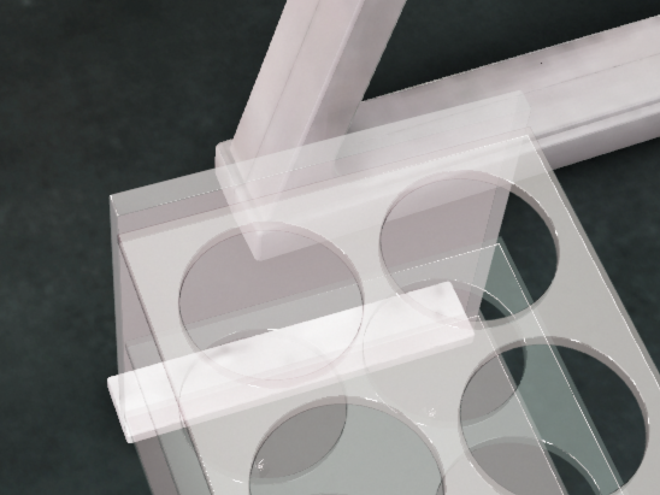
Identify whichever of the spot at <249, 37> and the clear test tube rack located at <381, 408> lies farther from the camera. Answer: spot at <249, 37>
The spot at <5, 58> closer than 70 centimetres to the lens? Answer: yes
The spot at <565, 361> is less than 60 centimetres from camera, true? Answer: yes
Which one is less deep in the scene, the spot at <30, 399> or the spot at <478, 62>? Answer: spot at <30, 399>
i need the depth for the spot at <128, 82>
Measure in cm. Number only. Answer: 41.8
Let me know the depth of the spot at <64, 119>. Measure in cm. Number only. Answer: 41.1
